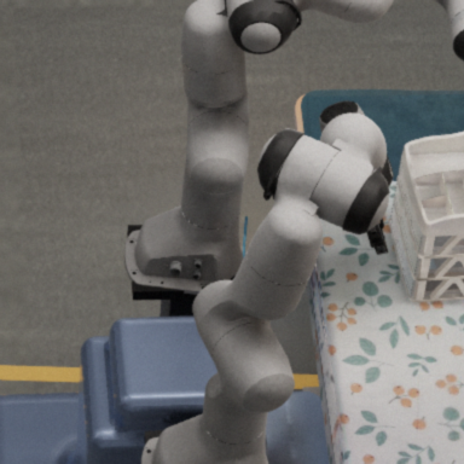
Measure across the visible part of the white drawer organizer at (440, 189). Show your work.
True span ~ 31.2 cm
Edge pixels: (443, 135), (453, 299)
Span in pixels = sqrt((453 - 443)**2 + (299 - 135)**2) = 164 px
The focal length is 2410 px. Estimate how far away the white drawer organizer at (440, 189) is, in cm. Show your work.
Depth = focal length * true span / span in pixels = 2410 * 31.2 / 164 = 458.5 cm
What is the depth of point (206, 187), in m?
4.249
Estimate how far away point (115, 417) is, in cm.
434.1
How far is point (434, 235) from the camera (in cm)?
442.9
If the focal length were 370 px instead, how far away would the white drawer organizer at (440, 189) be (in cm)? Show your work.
Depth = focal length * true span / span in pixels = 370 * 31.2 / 164 = 70.4 cm
